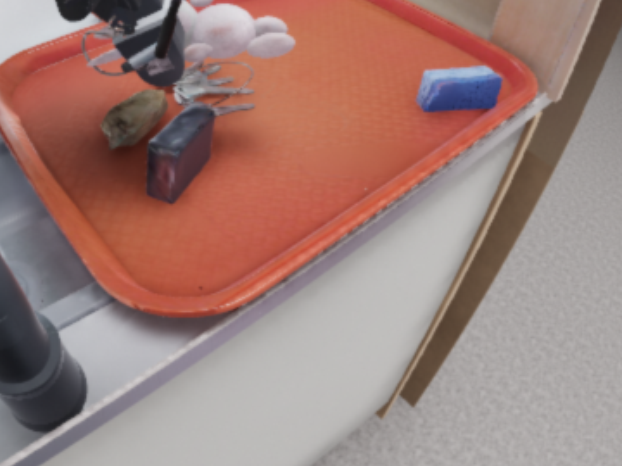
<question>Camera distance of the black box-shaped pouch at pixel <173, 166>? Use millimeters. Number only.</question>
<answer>285</answer>
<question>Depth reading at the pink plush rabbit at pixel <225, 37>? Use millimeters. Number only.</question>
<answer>268</answer>
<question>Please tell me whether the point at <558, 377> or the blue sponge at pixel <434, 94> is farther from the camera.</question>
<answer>point at <558, 377></answer>
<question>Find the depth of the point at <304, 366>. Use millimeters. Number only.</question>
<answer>466</answer>
